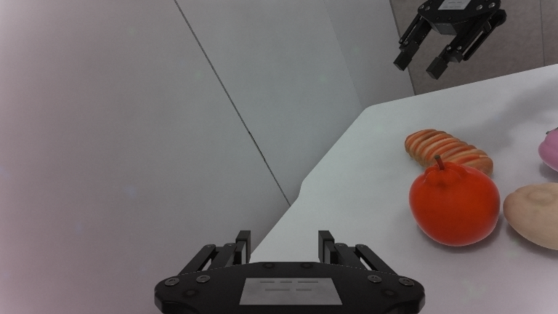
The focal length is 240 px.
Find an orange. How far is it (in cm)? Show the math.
Pixel: (451, 195)
Endpoints: (439, 242), (468, 166)
Span in the image = √((468 − 439)² + (242 − 166)²) = 81 px
Actual span ≈ 8.1 cm
Depth = focal length × actual span / span in the image = 240 × 8.1 / 81 = 24.0 cm
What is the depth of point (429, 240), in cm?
26.4
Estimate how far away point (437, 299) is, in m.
0.213
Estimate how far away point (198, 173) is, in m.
0.360
